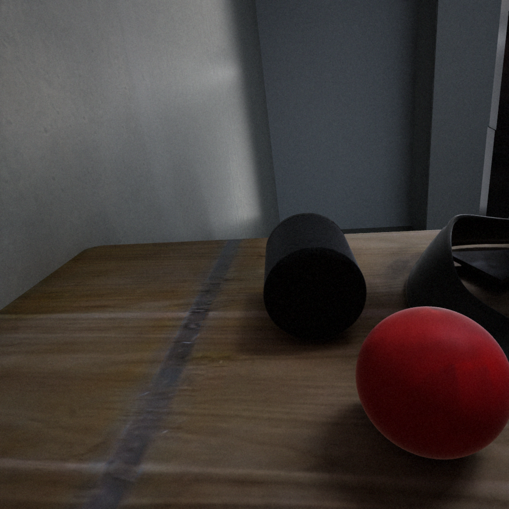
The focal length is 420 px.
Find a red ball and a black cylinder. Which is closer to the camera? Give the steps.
Red ball: at (463, 381), depth ≈ 18.7 cm
Black cylinder: at (307, 261), depth ≈ 30.9 cm
Compare the depths: 18.7 < 30.9
Closer: red ball
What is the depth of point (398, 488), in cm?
21.0
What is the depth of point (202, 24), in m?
1.36
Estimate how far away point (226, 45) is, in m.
1.72
